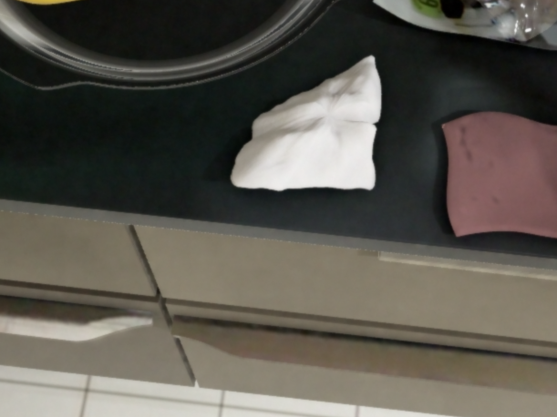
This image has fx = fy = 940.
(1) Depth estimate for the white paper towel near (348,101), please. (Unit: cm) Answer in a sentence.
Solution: Its depth is about 61.2 cm.
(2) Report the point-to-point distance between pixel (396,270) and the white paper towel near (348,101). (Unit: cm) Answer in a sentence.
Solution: I get 16.1 cm.
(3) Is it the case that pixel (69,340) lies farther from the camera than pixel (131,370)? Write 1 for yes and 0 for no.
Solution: 0
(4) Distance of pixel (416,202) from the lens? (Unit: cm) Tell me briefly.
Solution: Close to 61.8 cm.
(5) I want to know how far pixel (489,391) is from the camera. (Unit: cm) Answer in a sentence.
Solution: It's 109.4 cm away.
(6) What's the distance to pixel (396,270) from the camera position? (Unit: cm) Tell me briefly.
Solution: Close to 71.3 cm.
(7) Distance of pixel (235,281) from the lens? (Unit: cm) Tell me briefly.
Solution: About 79.2 cm.
